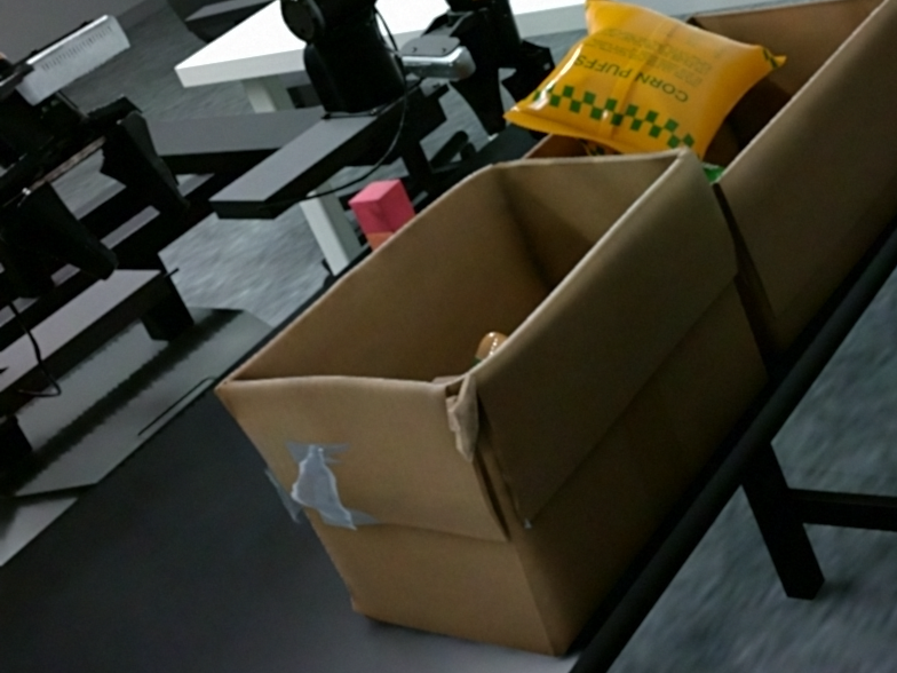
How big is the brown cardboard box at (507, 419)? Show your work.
Actual size ≈ 33.0 cm
Edges: (334, 564), (730, 235)
Size in pixels = sqrt((730 - 334)^2 + (564 - 235)^2) = 515 px
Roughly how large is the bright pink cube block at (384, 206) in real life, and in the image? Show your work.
Actual size ≈ 4.9 cm
Edges: (358, 219), (407, 195)
Size in pixels = sqrt((407 - 358)^2 + (219 - 195)^2) = 55 px
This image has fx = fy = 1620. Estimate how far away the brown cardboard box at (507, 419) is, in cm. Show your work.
Depth = focal length * actual size / size in pixels = 1620 * 33.0 / 515 = 103.8 cm
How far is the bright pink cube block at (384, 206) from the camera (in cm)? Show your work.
Depth = focal length * actual size / size in pixels = 1620 * 4.9 / 55 = 144.3 cm
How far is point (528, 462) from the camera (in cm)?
91.0
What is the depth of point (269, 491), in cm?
125.1
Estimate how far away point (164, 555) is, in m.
1.221
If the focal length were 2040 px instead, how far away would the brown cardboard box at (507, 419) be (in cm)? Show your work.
Depth = focal length * actual size / size in pixels = 2040 * 33.0 / 515 = 130.7 cm
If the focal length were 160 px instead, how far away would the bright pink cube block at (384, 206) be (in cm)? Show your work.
Depth = focal length * actual size / size in pixels = 160 * 4.9 / 55 = 14.3 cm
